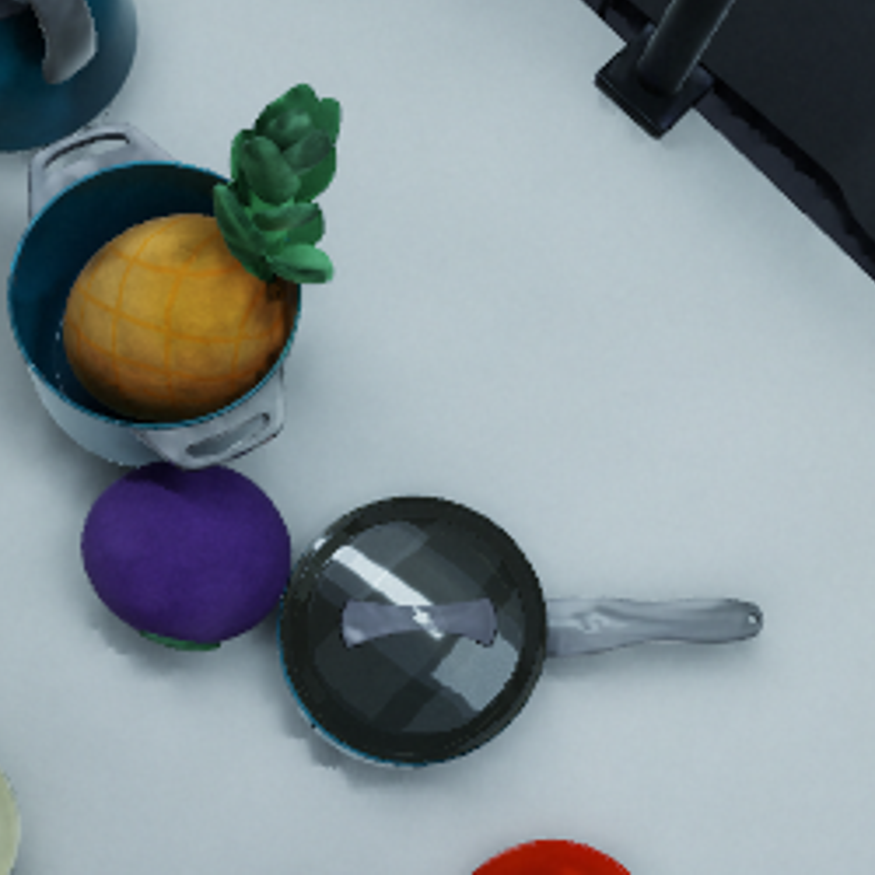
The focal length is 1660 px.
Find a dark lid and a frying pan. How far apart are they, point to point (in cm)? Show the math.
Dark lid: pixel (397, 631), depth ≈ 67.5 cm
Frying pan: pixel (614, 628), depth ≈ 71.4 cm
Difference in the image plane ≈ 8.8 cm
Depth difference = 71.4 − 67.5 = 3.9 cm
Distance = √(difference in the image plane² + depth difference²) = √(8.8² + 3.9²) = 9.6 cm
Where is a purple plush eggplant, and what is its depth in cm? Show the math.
Location: (222, 558)
Opposite edges: (127, 472), (247, 632)
Apparent size = √((247 − 127)² + (632 − 472)²) = 200 px
Actual size ≈ 8.1 cm
Depth = focal length × actual size / apparent size = 1660 × 8.1 / 200 = 67.2 cm
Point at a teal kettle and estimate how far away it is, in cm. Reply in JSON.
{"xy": [47, 61], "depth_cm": 70.1}
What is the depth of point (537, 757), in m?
0.718
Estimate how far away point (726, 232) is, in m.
0.816
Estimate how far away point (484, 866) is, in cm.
68.7
